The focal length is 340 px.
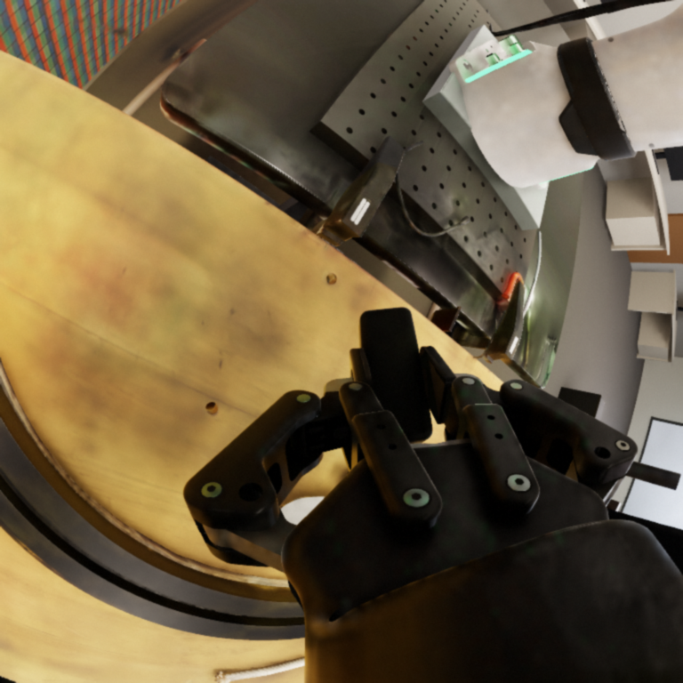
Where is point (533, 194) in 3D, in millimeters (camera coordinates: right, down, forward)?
(222, -171, 320)

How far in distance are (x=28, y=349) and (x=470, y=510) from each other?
0.818ft

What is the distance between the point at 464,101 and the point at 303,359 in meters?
0.285

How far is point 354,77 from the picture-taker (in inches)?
8.59

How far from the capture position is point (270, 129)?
0.692 ft

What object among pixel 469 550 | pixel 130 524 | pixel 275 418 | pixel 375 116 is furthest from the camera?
pixel 375 116

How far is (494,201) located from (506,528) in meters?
0.349

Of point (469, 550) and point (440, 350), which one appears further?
point (440, 350)

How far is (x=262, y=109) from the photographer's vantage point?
0.205 meters

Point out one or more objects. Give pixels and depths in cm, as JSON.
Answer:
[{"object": "white rope", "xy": [265, 669], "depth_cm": 25.5}, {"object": "black curved track", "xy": [132, 561], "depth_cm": 16.6}]

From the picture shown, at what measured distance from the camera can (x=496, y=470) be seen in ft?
0.231

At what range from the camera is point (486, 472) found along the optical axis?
7.3 cm

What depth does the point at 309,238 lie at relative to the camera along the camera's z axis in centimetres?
24.7

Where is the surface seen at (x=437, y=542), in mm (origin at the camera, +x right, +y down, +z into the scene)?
(20, 42, 60)

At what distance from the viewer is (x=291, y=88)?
0.698 feet

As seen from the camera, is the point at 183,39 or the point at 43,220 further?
the point at 183,39

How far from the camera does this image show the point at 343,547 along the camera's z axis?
0.198ft

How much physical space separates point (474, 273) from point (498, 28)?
44.5 centimetres
